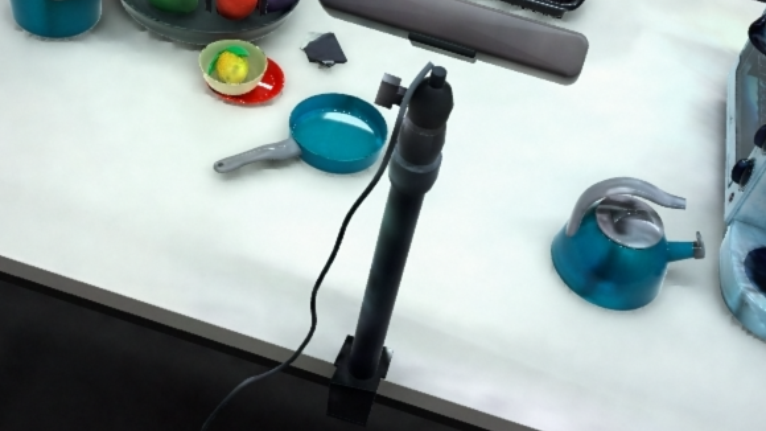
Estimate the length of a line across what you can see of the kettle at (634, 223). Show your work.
True span ≈ 7.0 cm
Endpoints: (598, 206), (661, 237)
Span in pixels = sqrt((661 - 598)^2 + (237 - 206)^2) = 70 px
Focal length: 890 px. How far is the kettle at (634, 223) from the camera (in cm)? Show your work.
Distance from the camera = focal length * true span / span in pixels = 890 * 7.0 / 70 = 89.0 cm
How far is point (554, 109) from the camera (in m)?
1.17
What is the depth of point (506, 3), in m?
1.33
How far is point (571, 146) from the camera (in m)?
1.12
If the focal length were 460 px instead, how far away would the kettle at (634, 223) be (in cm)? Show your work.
Distance from the camera = focal length * true span / span in pixels = 460 * 7.0 / 70 = 46.0 cm
